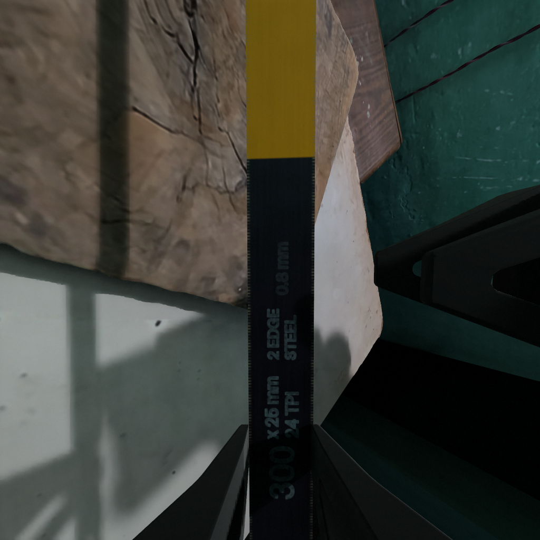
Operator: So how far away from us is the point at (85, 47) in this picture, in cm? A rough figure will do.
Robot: Around 10 cm
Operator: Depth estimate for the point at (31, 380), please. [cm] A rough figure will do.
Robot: Around 12 cm
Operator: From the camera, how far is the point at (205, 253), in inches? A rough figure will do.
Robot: Around 6 in
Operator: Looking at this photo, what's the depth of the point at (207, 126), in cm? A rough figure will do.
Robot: Around 14 cm
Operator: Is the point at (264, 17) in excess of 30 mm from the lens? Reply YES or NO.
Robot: YES
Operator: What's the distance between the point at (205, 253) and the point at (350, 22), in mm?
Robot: Around 374 mm
